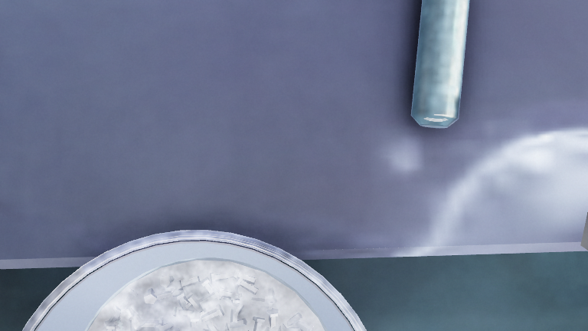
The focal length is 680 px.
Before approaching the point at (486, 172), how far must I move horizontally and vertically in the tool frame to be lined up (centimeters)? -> Right by 4.4 cm; down by 2.6 cm.
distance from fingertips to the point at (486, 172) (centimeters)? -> Around 7.0 cm.
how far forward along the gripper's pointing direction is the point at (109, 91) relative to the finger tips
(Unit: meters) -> Around 0.056 m.
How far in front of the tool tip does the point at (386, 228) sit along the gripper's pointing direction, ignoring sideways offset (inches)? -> Around 1.7 in.
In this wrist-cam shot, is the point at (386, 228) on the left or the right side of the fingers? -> Right.
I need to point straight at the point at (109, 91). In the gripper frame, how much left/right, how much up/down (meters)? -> Left by 0.032 m; down by 0.011 m.
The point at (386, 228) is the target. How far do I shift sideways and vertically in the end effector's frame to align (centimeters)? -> Right by 2.3 cm; down by 3.5 cm.
